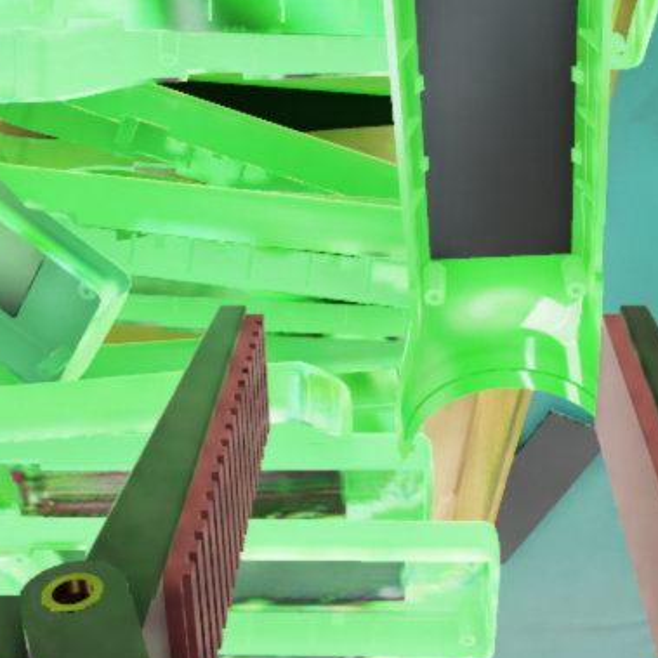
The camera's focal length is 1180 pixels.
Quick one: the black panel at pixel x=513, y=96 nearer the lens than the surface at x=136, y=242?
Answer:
Yes.
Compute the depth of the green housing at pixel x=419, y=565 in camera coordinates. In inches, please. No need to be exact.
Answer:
~13 in.
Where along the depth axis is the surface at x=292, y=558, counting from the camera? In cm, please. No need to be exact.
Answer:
~30 cm.
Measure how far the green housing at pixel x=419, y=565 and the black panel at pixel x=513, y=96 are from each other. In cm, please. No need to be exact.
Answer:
~14 cm.
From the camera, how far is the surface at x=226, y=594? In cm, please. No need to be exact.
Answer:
~16 cm.
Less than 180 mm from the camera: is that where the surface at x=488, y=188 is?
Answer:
No.
